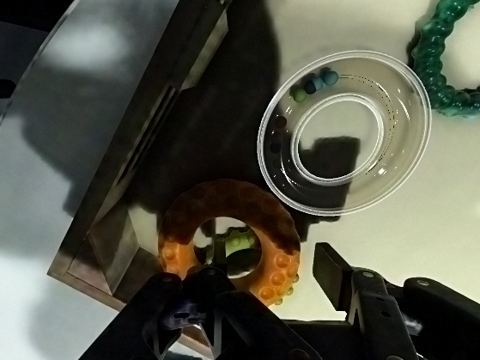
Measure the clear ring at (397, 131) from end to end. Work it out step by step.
Real size ≈ 8.0 cm
Opposite edges: (289, 78), (398, 187)
Size in pixels = sqrt((398 - 289)^2 + (187 - 78)^2) = 154 px
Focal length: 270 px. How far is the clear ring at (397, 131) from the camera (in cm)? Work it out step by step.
Depth = focal length * real size / size in pixels = 270 * 8.0 / 154 = 14.0 cm
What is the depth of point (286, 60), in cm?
14.0
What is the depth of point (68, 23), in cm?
14.4
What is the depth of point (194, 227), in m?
0.164
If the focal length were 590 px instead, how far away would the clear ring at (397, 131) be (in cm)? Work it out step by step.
Depth = focal length * real size / size in pixels = 590 * 8.0 / 154 = 30.6 cm
